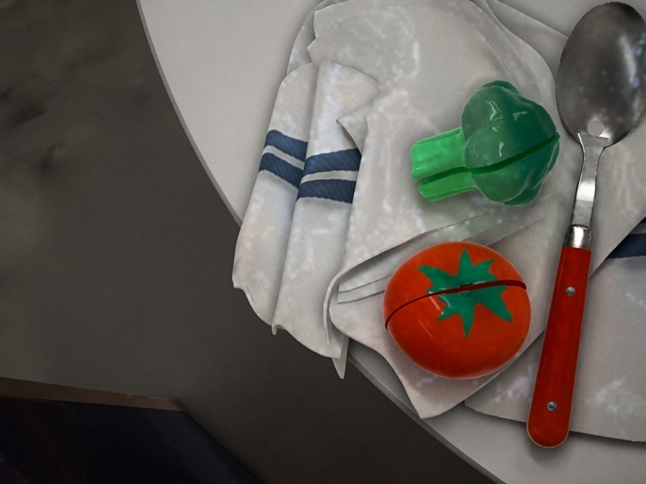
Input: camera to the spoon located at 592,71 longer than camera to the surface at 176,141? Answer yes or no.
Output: no
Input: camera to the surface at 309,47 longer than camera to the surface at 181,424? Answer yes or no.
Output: no
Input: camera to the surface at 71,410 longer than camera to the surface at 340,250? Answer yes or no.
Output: yes
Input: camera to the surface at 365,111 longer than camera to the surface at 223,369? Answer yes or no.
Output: no
